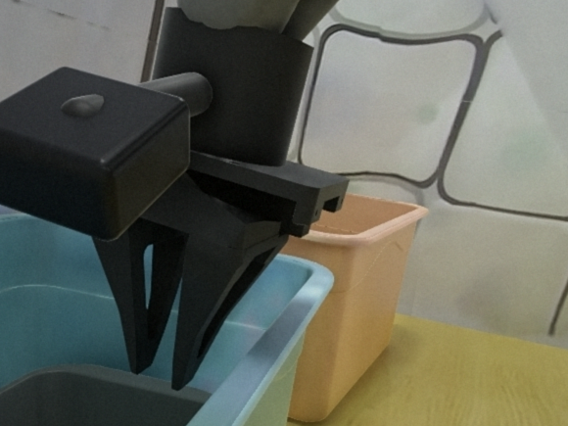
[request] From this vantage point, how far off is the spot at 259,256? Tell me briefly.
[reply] The spot at 259,256 sits about 25.8 centimetres away.
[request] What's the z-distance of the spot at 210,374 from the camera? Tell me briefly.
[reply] Roughly 38.6 centimetres from the viewpoint.
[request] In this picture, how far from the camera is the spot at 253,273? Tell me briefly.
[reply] It's roughly 26.5 centimetres from the lens.
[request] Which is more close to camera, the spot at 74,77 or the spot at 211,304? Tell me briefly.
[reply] The closer one is the spot at 74,77.
